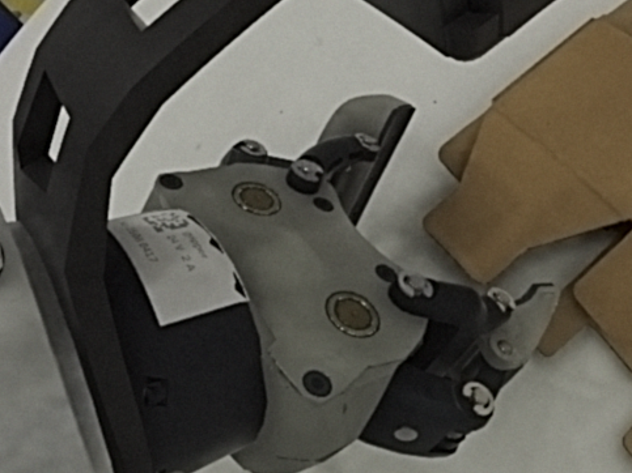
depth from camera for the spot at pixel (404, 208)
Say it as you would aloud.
twenty-three centimetres
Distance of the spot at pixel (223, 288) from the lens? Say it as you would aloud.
nine centimetres
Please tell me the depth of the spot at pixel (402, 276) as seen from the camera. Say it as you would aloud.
twelve centimetres
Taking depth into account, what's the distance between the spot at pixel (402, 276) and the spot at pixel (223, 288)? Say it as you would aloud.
four centimetres
